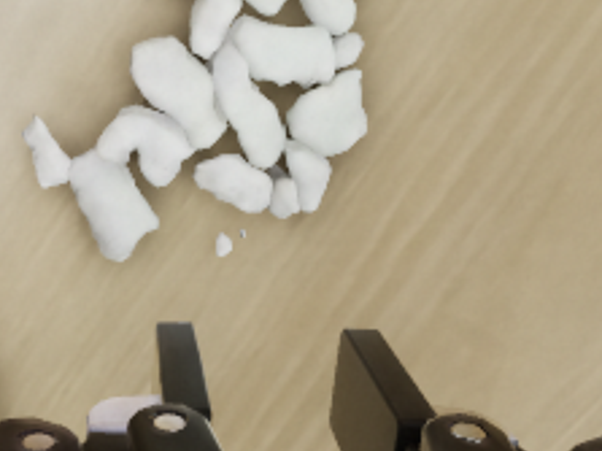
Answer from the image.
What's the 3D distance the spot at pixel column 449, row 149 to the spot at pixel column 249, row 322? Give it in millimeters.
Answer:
roughly 73 mm
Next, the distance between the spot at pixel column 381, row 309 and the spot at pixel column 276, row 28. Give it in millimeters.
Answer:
Straight line: 87 mm.
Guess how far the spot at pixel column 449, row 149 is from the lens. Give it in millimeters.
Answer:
259 mm or so.
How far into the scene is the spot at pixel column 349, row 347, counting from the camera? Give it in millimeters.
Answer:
About 168 mm from the camera.
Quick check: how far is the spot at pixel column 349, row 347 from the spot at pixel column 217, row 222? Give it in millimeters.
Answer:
Roughly 91 mm.
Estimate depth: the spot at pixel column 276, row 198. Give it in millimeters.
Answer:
The spot at pixel column 276, row 198 sits about 247 mm away.
